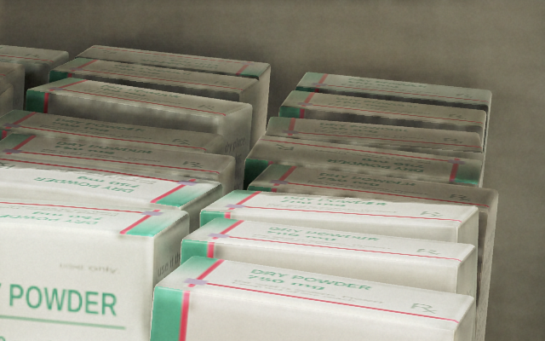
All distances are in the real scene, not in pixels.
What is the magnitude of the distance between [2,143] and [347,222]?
0.12 meters

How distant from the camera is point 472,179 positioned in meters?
0.59

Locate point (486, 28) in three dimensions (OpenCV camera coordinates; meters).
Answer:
(0.078, -0.051, 0.768)

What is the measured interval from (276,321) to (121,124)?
0.625ft

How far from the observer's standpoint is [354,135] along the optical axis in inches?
25.14

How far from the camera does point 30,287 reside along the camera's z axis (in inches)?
19.43

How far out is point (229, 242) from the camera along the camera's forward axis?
19.49 inches

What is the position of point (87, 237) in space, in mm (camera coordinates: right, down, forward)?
(-43, 15, 488)

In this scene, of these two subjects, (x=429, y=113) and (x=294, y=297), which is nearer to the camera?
(x=294, y=297)

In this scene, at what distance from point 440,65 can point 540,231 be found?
0.07 meters

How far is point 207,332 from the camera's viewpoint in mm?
459

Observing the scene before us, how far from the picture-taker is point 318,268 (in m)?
0.49

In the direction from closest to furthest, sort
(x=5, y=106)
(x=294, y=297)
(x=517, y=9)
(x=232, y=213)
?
(x=294, y=297)
(x=232, y=213)
(x=5, y=106)
(x=517, y=9)

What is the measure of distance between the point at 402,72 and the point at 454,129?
0.342ft

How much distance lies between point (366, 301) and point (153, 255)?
0.178 feet

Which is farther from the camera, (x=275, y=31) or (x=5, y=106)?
(x=275, y=31)

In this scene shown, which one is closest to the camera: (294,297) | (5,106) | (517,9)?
(294,297)

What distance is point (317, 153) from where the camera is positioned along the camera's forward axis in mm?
611

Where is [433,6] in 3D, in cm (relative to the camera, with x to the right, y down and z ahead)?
(5.9, -6.0, 76.9)

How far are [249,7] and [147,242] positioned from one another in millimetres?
304

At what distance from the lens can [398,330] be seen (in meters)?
0.45

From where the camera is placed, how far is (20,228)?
492 mm

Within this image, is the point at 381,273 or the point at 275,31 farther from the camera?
the point at 275,31
